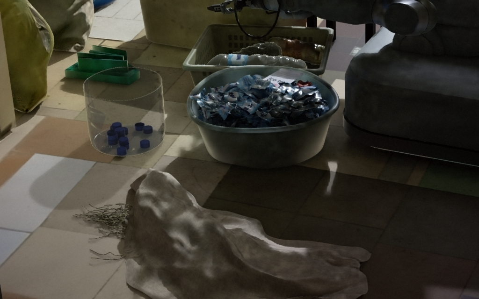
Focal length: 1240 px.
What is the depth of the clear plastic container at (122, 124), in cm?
360.9
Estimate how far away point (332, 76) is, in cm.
405.4
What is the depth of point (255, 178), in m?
3.482
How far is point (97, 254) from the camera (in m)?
3.172
